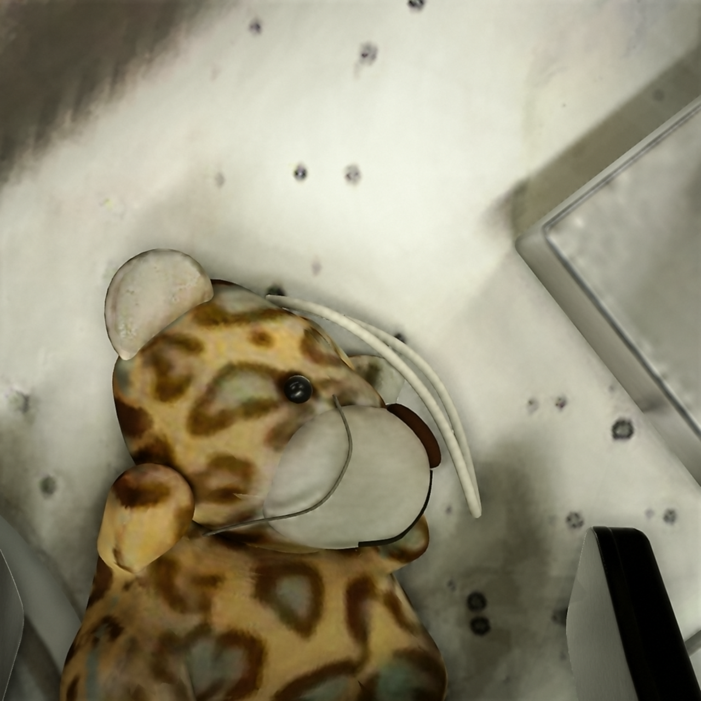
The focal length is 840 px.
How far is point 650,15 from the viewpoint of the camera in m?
0.12

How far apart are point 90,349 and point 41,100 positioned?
38 mm

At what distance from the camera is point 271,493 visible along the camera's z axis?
3.74 inches

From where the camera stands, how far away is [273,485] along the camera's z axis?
0.10 metres

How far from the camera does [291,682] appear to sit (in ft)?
0.33

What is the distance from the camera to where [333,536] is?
9.3 centimetres

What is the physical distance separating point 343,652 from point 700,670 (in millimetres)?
56

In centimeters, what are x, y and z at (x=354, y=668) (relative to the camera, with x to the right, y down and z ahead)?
(0.1, 4.0, 10.6)

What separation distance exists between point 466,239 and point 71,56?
6.5 cm

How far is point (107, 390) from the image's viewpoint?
0.13 meters

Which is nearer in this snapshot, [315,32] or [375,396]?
[375,396]

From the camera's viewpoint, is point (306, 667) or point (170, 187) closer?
point (306, 667)

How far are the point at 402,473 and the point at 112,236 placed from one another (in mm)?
63

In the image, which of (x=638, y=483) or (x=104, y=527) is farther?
(x=638, y=483)

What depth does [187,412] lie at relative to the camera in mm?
94

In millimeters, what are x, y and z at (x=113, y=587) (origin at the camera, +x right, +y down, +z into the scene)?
(-27, 28, 97)

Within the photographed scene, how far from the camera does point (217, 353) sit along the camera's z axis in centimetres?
9.6

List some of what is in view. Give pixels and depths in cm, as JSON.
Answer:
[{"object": "stuffed toy animal", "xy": [250, 500], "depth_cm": 9.6}]
